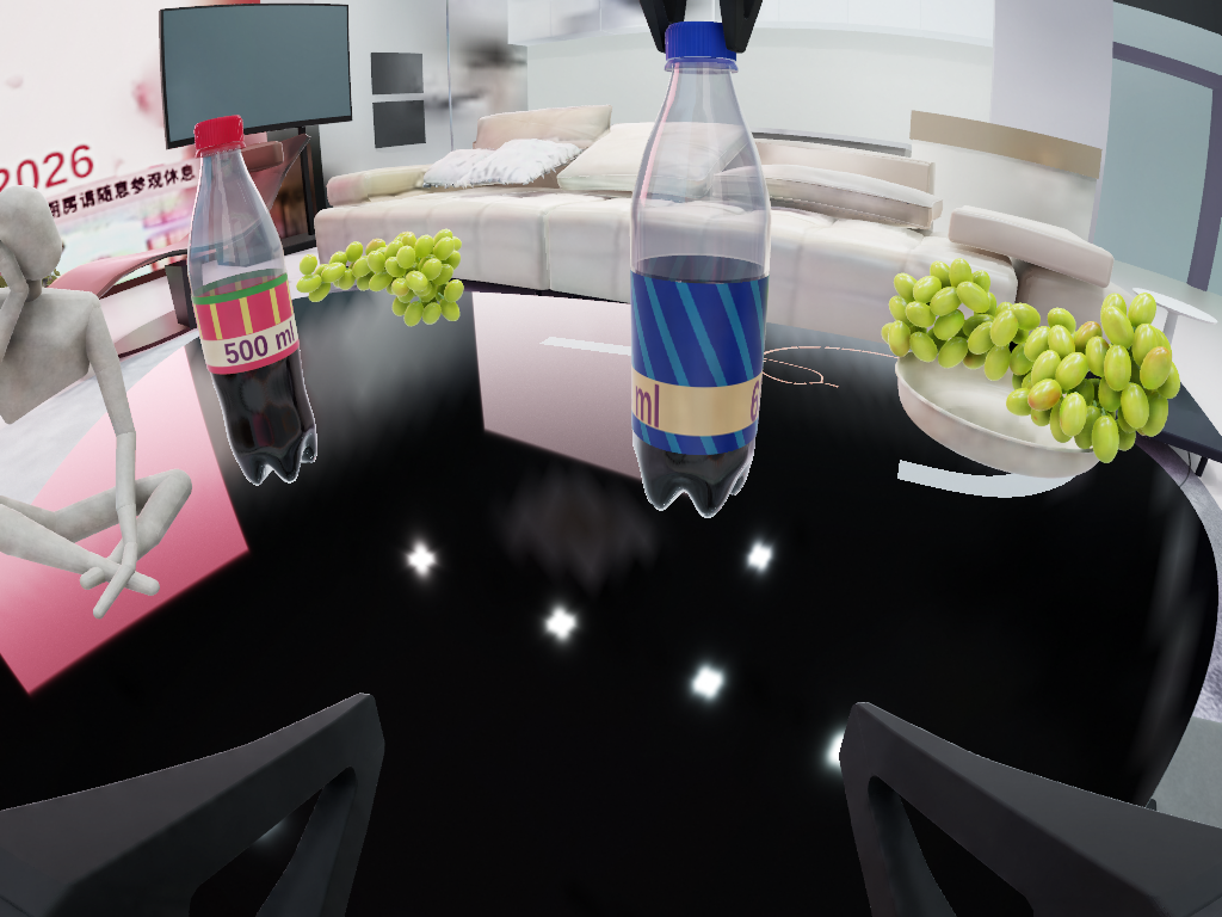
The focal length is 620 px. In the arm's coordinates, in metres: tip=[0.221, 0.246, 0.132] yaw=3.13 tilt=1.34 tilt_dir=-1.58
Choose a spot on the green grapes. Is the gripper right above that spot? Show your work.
Green grapes: at (1137, 400)
Where the gripper would land: (612, 909)
Error right in the image ≈ 0.337 m
Error up in the image ≈ 0.210 m
Image right, in the arm's axes = (cos(yaw), sin(yaw)) = (cos(3.13), sin(3.13)) = (-1.000, 0.012)
Image up, in the arm's axes = (-sin(yaw), cos(yaw)) = (-0.012, -1.000)
Move = error right · image right + error up · image up = 0.337 · (-1.000, 0.012) + 0.210 · (-0.012, -1.000) = (-0.340, -0.206) m
Goal = tip + move = (0.221, 0.246) + (-0.340, -0.206) = (-0.119, 0.040) m
Length of the move = √((-0.340)² + (-0.206)²) = 0.398 m
Lined up (within 0.02 m)? 0.398 ≥ 0.02, so no
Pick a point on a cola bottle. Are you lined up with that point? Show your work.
Cola bottle: at (701, 337)
Where the gripper would land: (612, 909)
Error right in the image ≈ 0.036 m
Error up in the image ≈ 0.180 m
Image right, in the arm's axes = (cos(yaw), sin(yaw)) = (cos(3.13), sin(3.13)) = (-1.000, 0.012)
Image up, in the arm's axes = (-sin(yaw), cos(yaw)) = (-0.012, -1.000)
Move = error right · image right + error up · image up = 0.036 · (-1.000, 0.012) + 0.180 · (-0.012, -1.000) = (-0.038, -0.180) m
Goal = tip + move = (0.221, 0.246) + (-0.038, -0.180) = (0.183, 0.066) m
Length of the move = √((-0.038)² + (-0.180)²) = 0.184 m
Lined up (within 0.02 m)? 0.184 ≥ 0.02, so no
